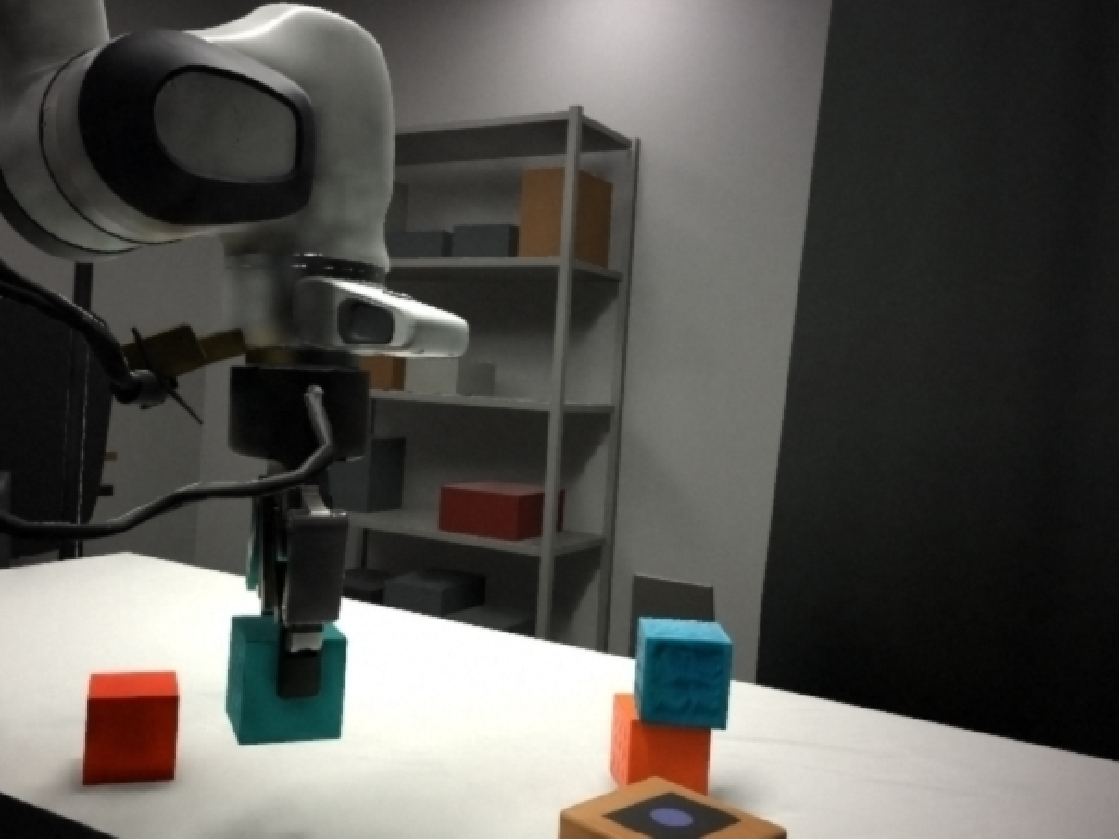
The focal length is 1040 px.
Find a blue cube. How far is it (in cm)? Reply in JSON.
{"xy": [675, 689], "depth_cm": 65.1}
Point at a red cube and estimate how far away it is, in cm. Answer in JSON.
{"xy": [123, 743], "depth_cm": 64.2}
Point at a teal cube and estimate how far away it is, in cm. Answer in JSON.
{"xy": [254, 658], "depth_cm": 53.5}
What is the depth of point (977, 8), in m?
1.160
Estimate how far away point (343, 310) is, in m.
0.516
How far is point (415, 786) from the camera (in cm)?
67.0
